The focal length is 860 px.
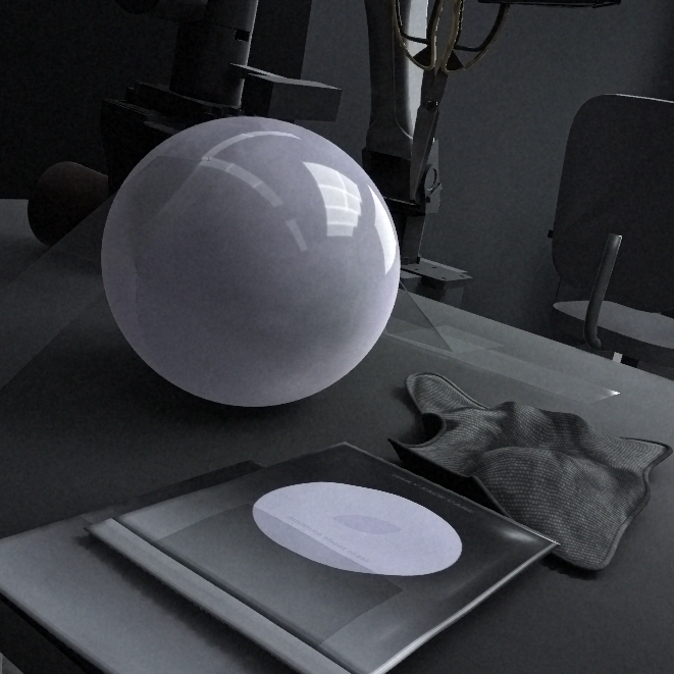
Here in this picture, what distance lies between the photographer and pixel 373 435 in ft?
1.649

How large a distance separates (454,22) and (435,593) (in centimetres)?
46.1

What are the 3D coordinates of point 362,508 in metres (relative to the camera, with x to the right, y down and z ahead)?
(0.011, 0.076, 0.378)

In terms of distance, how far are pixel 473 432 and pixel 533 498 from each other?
0.076m

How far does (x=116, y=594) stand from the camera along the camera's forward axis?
0.973 ft

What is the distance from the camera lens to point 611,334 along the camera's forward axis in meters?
2.494

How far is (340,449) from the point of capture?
1.459 ft

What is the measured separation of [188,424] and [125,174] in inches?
12.15

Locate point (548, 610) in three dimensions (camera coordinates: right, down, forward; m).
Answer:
(0.088, 0.114, 0.351)

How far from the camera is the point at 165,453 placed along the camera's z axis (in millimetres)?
433

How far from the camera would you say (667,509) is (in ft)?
1.549

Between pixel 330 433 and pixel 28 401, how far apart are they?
16.8 cm

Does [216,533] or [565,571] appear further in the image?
[565,571]

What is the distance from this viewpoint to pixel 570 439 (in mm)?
504

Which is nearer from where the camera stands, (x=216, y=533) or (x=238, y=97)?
(x=216, y=533)

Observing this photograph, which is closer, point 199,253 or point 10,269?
point 199,253

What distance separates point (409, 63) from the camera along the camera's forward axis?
0.915 m
